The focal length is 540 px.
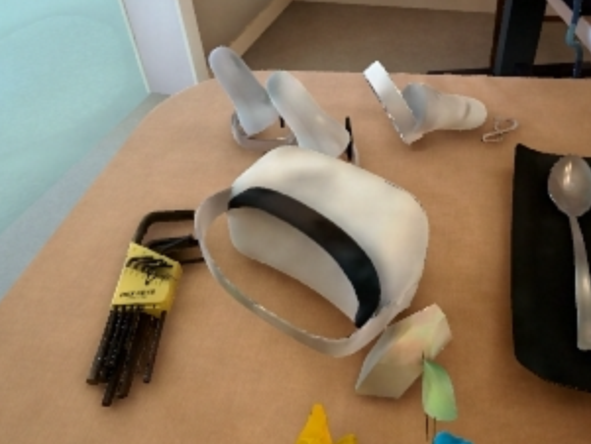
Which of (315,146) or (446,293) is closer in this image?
(446,293)

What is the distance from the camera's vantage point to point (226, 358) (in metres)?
0.422

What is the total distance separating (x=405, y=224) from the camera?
38.5cm

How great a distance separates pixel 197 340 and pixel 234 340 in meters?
0.030

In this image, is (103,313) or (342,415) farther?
(103,313)

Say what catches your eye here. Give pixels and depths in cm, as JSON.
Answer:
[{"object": "white vr controller", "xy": [462, 112], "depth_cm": 57.1}, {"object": "silver spoon", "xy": [572, 187], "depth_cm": 49.0}, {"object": "artificial flowers", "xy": [395, 376], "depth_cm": 37.4}, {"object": "white vr headset", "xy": [317, 215], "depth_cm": 39.2}]

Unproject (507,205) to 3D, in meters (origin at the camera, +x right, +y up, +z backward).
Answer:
(0.206, 0.017, -0.512)

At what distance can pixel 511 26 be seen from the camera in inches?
69.04

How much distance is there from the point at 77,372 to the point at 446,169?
39.1 cm

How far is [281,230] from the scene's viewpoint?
43.2 centimetres

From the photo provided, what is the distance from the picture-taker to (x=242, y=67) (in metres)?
0.560

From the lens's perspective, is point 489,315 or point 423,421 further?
point 489,315

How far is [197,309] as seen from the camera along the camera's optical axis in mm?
459

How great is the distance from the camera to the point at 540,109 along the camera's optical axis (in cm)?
62.5

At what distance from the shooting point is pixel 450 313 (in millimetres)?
430

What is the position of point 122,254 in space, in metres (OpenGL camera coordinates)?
(-0.161, -0.029, -0.515)

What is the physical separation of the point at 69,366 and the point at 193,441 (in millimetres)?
124

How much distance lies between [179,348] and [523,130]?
0.437 m
